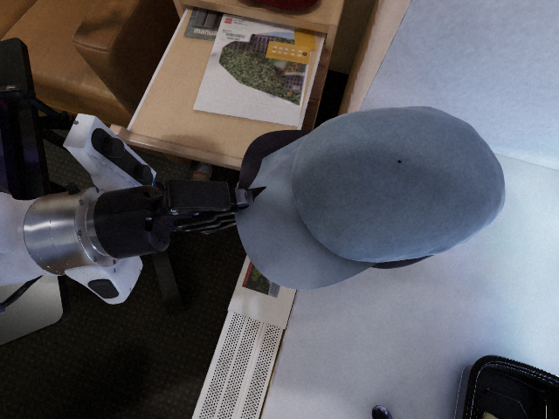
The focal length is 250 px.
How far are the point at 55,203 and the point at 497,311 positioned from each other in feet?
1.82

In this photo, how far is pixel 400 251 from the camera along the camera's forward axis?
225mm

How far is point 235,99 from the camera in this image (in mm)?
541

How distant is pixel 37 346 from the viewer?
3.384 feet

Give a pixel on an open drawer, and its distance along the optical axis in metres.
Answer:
[180, 133], 0.519 metres

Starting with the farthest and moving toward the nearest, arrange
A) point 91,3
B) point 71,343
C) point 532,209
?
point 71,343
point 91,3
point 532,209

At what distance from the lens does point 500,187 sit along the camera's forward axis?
0.22m

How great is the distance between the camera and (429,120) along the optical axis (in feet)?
0.75

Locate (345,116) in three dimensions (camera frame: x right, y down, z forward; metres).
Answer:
(0.064, -0.090, 0.243)

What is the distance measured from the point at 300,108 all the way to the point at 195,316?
3.099ft

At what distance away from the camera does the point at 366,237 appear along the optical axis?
0.21 metres

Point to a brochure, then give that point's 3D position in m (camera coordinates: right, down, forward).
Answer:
(232, 68), at (-0.105, -0.316, 0.564)

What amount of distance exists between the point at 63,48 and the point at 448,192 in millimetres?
1245

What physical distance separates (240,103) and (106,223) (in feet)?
1.29

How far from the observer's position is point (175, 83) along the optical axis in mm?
555

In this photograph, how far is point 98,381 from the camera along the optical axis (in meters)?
1.00

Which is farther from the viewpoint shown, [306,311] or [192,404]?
[192,404]

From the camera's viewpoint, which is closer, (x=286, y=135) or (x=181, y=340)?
(x=286, y=135)

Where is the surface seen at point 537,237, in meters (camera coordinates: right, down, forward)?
(0.395, 0.043, 0.385)
